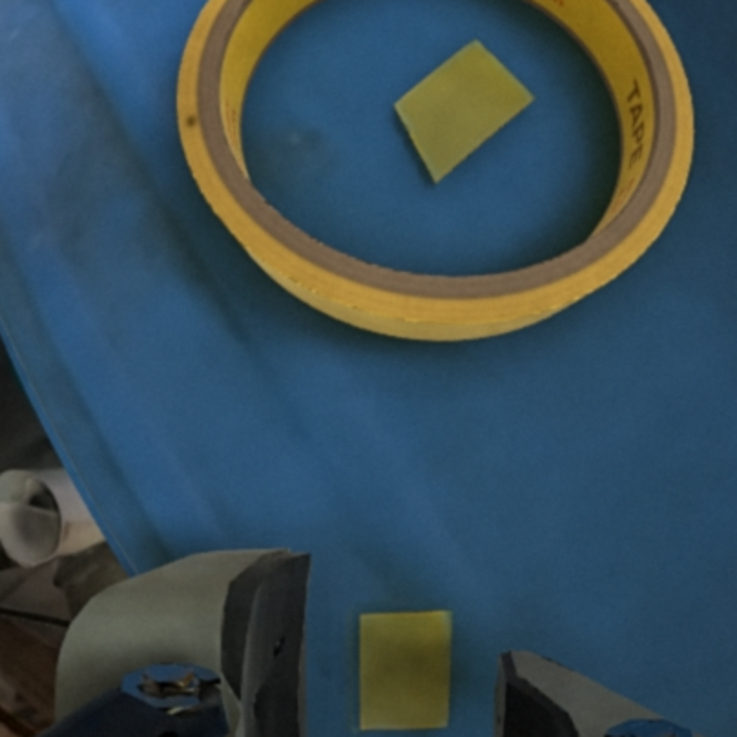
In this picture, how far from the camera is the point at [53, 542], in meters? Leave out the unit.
0.475

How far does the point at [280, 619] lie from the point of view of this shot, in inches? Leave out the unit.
2.6

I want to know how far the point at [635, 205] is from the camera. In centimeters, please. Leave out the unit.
8.2

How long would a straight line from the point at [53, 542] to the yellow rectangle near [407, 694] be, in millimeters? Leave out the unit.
501

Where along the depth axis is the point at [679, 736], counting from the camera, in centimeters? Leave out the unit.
4.0

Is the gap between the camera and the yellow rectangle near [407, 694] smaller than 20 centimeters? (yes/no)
Yes

